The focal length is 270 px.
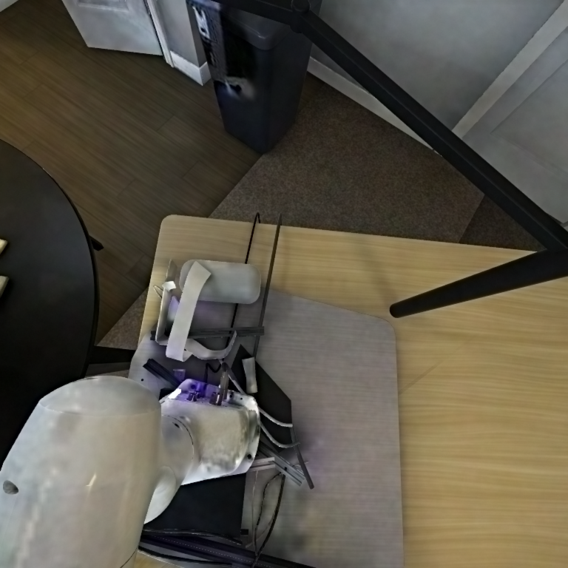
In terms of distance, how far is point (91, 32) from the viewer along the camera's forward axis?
1.596 metres

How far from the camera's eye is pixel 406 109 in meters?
0.325

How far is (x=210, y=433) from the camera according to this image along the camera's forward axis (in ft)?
1.494

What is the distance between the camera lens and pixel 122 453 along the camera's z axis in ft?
0.683

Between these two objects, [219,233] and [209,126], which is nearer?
[219,233]

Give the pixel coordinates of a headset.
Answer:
(214,285)

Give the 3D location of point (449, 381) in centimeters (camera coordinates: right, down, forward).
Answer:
(40.2, 23.6, 66.7)

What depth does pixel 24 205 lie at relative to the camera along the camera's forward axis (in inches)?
25.68

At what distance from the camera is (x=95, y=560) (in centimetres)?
19.0

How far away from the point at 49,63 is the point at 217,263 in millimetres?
2094

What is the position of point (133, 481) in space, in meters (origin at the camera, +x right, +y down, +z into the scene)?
(-0.117, 0.153, 0.213)

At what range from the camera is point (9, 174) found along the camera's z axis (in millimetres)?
668

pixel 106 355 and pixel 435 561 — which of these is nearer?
pixel 435 561

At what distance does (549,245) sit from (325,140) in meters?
1.618

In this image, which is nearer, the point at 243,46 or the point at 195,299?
the point at 195,299

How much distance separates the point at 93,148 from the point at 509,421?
213.3 cm

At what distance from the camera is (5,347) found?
57.4 centimetres

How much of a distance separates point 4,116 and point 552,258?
7.911 feet
